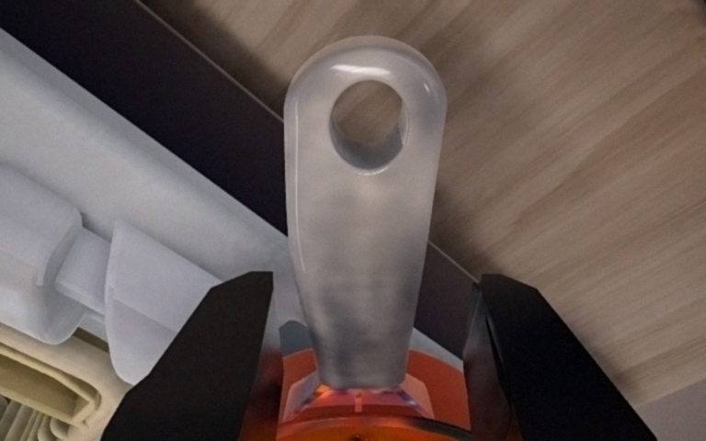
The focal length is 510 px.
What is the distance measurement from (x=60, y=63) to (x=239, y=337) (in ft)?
0.23

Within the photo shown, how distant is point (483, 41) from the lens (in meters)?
0.17

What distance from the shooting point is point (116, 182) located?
0.344ft

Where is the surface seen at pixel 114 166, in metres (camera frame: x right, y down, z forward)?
(-0.048, -0.011, 0.103)

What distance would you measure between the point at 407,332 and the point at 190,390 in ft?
0.12

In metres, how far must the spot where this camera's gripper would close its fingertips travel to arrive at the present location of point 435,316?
0.07

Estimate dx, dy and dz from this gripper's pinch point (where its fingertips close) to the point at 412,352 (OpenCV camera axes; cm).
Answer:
(1.2, 1.6, 3.2)

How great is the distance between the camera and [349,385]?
9.7 cm

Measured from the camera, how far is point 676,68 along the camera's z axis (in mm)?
177

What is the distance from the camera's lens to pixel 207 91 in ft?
0.48

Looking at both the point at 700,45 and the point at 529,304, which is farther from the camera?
the point at 700,45

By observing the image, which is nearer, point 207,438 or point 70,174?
point 207,438

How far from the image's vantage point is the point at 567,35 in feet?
0.56

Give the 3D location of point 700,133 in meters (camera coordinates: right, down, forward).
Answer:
(0.130, -0.033, 0.192)

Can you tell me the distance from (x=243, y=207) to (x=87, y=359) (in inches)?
2.40

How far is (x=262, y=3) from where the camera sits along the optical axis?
164 mm

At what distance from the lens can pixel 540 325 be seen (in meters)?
0.08

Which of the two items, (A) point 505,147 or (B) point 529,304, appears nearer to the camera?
(B) point 529,304

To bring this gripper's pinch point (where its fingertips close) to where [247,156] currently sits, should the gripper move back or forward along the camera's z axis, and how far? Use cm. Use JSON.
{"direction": "forward", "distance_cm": 4.0}

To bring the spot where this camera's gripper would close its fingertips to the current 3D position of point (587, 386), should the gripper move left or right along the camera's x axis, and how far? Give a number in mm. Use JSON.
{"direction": "right", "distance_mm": 29}

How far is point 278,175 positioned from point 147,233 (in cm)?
4.4

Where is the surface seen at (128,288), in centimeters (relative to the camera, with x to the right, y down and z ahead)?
(-4.6, 1.4, 10.6)

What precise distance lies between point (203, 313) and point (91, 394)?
81mm

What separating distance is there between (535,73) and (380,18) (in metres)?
0.06

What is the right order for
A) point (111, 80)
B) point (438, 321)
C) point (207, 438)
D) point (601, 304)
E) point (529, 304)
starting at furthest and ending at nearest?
point (601, 304) → point (438, 321) → point (111, 80) → point (529, 304) → point (207, 438)

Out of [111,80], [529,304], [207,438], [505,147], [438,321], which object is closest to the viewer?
[207,438]

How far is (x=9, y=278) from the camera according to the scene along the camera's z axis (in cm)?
9.6
